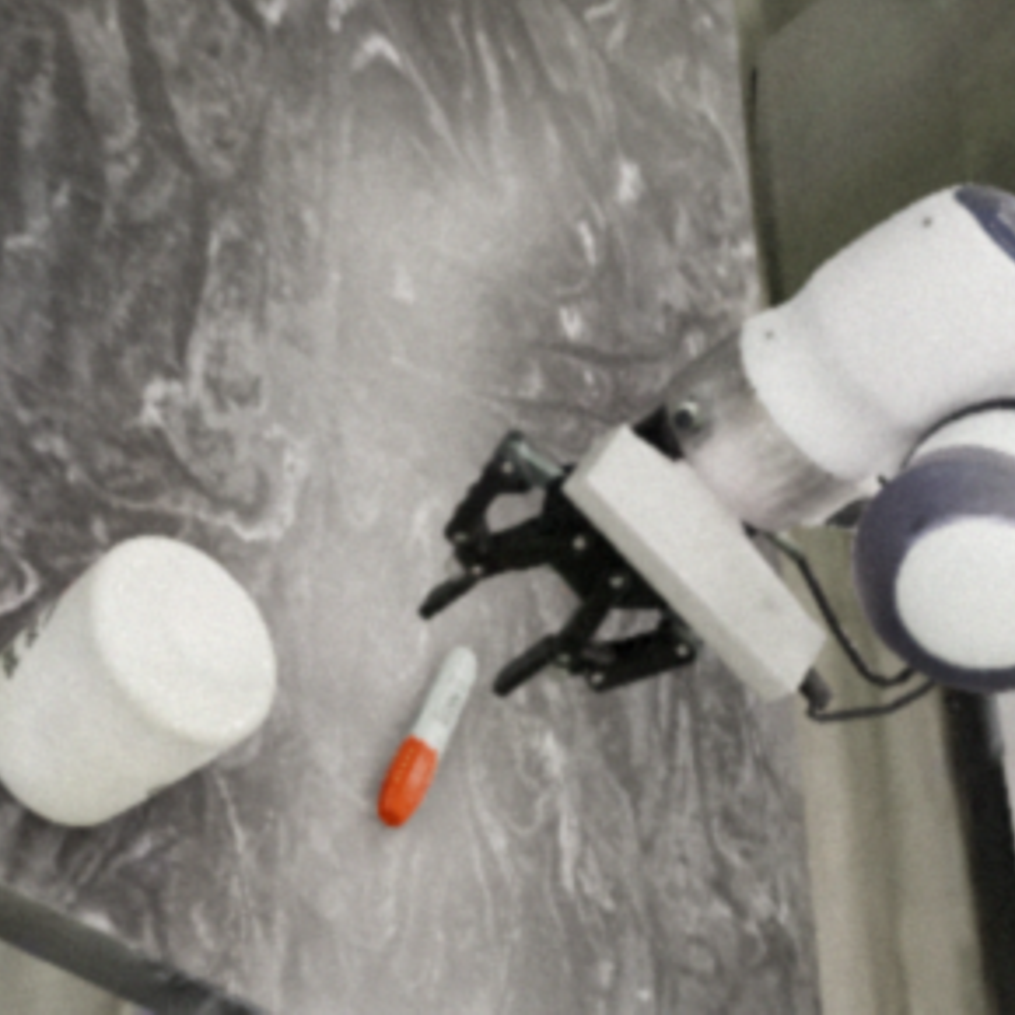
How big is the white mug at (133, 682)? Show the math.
Physical size ≈ 13.6 cm
Edge pixels: (13, 794), (240, 585)
Apparent size = √((240 − 13)² + (794 − 585)²) = 309 px
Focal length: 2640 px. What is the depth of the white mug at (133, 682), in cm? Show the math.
Distance = focal length × physical size ÷ apparent size = 2640 × 13.6 ÷ 309 = 116.2 cm
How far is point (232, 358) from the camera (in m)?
1.43
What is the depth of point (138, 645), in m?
1.11
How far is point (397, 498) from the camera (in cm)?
146.1
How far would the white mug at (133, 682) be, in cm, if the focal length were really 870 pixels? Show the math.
Distance = focal length × physical size ÷ apparent size = 870 × 13.6 ÷ 309 = 38.3 cm
